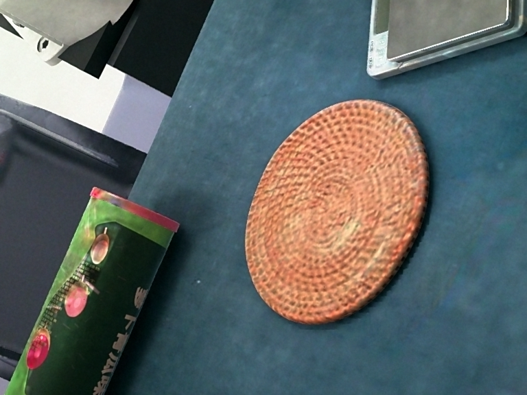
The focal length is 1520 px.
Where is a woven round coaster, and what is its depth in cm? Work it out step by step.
Position in the image: (320, 181)
Edges: (284, 316), (390, 105)
Apparent size = √((390 − 284)² + (316 − 105)²) = 236 px
Actual size ≈ 15.9 cm
Depth = focal length × actual size / apparent size = 1520 × 15.9 / 236 = 102.4 cm
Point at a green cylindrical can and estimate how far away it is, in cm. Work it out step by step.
Position in the image: (95, 258)
Edges: (50, 290), (133, 326)
Apparent size = √((133 − 50)² + (326 − 290)²) = 90 px
Actual size ≈ 6.6 cm
Depth = focal length × actual size / apparent size = 1520 × 6.6 / 90 = 111.5 cm
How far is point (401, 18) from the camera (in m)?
1.02
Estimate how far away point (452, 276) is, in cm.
94.3
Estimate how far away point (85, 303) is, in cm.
109.3
